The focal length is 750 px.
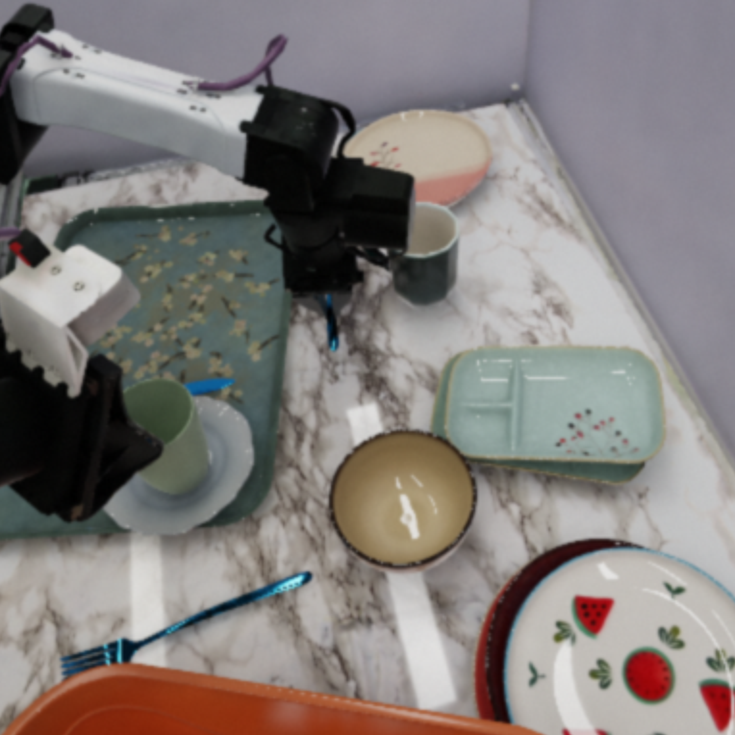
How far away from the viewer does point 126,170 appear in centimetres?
110.6

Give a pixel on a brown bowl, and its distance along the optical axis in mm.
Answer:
(408, 510), 735 mm

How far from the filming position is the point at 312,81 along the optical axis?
3.524 ft

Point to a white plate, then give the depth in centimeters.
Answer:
[589, 684], 61.1 centimeters

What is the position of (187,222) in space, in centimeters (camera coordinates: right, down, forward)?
(-23.4, -19.5, 100.3)

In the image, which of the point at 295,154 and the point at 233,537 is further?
the point at 233,537

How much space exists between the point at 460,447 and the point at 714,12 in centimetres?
46.1

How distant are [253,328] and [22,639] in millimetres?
365

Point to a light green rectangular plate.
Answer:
[505,397]

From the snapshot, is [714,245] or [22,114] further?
[714,245]

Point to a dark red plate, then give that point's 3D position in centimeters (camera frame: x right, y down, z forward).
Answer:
[553,560], at (16.4, 16.6, 66.3)

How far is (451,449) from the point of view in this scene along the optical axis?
70.6 cm

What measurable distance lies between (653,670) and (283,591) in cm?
32.1

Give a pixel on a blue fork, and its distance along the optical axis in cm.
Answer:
(118, 647), 70.7 cm

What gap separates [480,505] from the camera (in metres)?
0.742

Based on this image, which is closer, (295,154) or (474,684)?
(295,154)

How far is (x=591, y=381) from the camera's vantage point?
0.771 metres

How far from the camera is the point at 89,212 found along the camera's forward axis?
39.84 inches

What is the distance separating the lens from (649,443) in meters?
0.711

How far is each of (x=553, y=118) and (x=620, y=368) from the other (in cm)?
43.6

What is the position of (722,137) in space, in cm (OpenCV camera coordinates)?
(31.6, -20.4, 61.7)

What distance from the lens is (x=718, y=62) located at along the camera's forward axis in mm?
594
